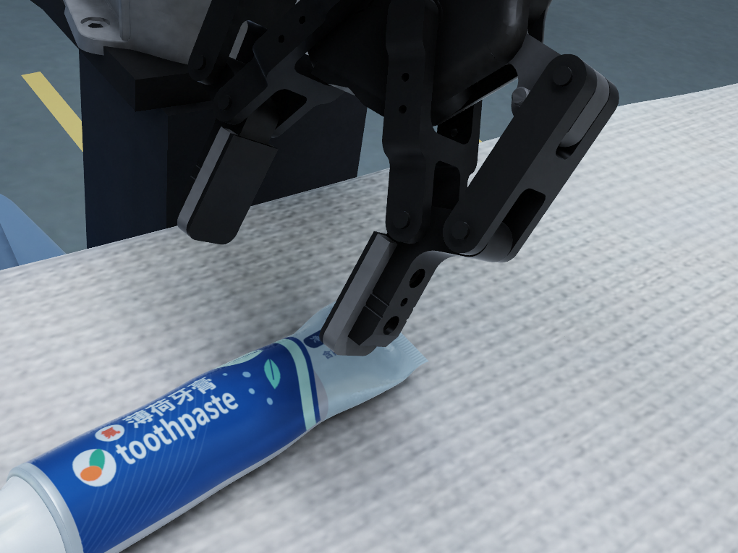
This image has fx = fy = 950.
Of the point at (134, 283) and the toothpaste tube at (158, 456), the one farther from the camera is the point at (134, 283).
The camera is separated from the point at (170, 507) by 12 inches.
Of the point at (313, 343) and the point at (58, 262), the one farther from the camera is the point at (58, 262).
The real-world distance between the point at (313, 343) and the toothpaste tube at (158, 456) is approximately 3 inches.
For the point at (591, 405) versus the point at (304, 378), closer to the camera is the point at (304, 378).
